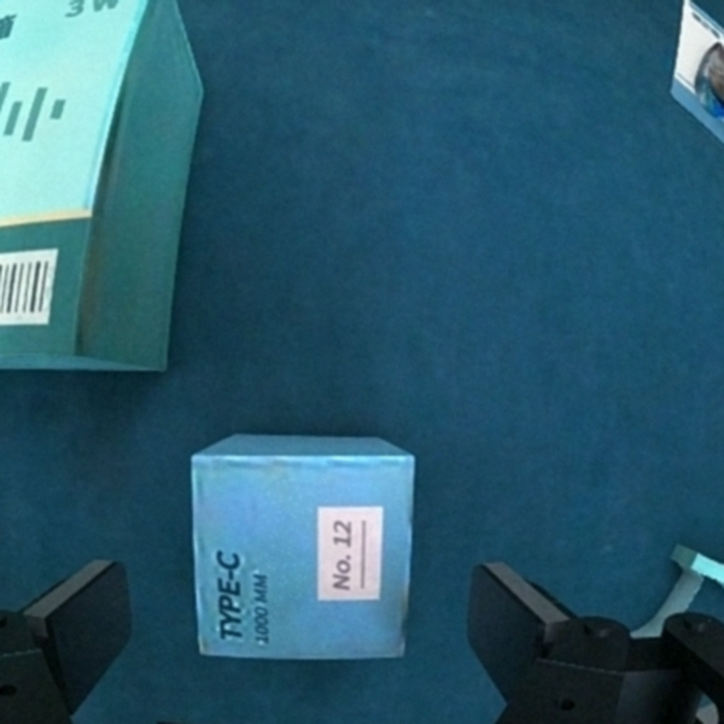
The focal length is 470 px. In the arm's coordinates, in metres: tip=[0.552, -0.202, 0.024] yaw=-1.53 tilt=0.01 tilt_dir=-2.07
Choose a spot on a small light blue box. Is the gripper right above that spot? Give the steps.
Small light blue box: at (316, 502)
Spot straight below the gripper: (300, 559)
Gap right in the image ≈ 0.005 m
Gap up in the image ≈ 0.018 m
Image right, in the arm's axes = (cos(yaw), sin(yaw)) = (cos(-1.53), sin(-1.53)) = (0.041, -0.999)
Image up, in the arm's axes = (-sin(yaw), cos(yaw)) = (0.999, 0.041)
Move = gap right · image right + gap up · image up = 0.005 · (0.041, -0.999) + 0.018 · (0.999, 0.041) = (0.018, -0.004) m
New position = tip + move = (0.552, -0.202) + (0.018, -0.004) = (0.570, -0.206) m
Distance to move = √(0.018² + (-0.004)²) = 0.018 m
Lined up (within 0.02 m)? 0.018 < 0.02, so yes
